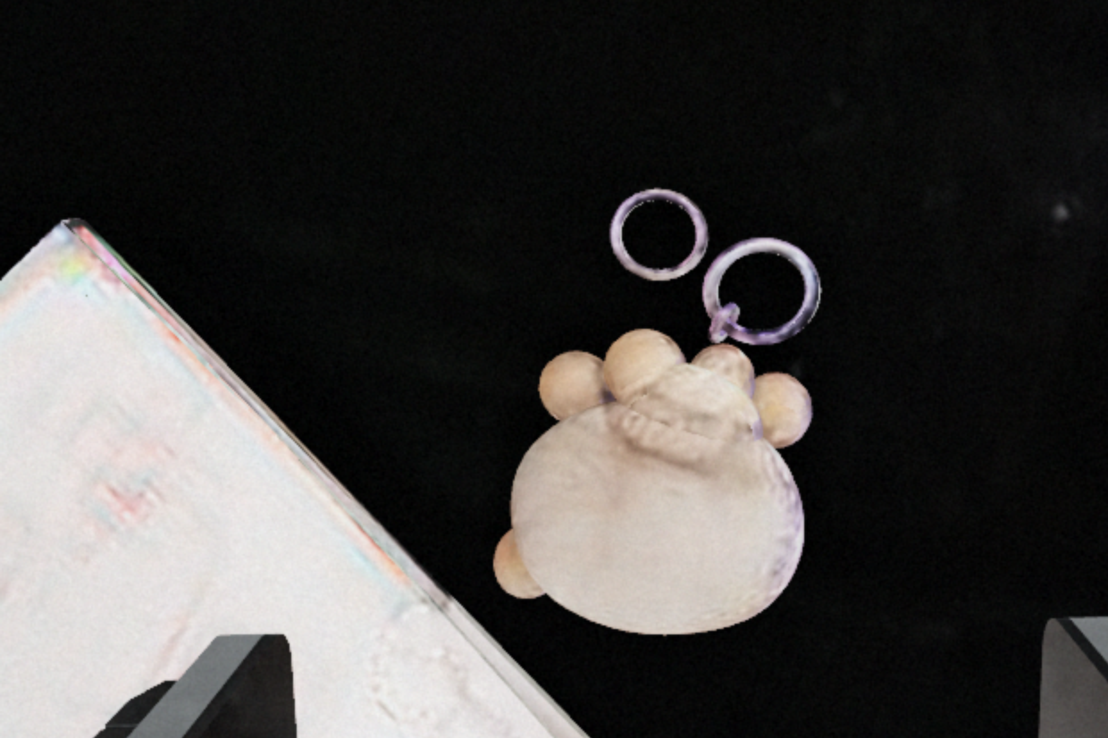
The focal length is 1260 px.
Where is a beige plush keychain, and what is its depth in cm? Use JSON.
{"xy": [601, 492], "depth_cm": 27.7}
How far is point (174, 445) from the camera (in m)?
0.307
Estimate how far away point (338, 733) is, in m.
0.322
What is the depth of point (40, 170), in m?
0.303
